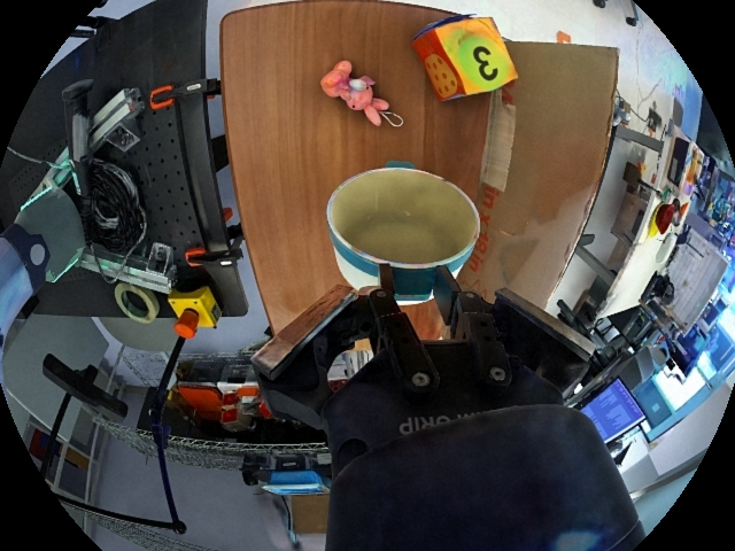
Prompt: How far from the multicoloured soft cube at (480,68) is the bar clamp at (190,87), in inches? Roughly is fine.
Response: Roughly 13 in in a straight line.

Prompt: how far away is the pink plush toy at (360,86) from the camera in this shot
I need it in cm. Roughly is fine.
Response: Around 23 cm.

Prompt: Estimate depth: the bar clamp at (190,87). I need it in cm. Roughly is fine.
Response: Roughly 21 cm from the viewpoint.

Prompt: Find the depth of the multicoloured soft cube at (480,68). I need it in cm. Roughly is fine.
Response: I'd say 19 cm.

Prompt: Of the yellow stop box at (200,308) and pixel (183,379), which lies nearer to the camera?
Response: Going with the yellow stop box at (200,308).

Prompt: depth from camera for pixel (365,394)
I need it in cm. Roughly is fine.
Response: 7 cm.

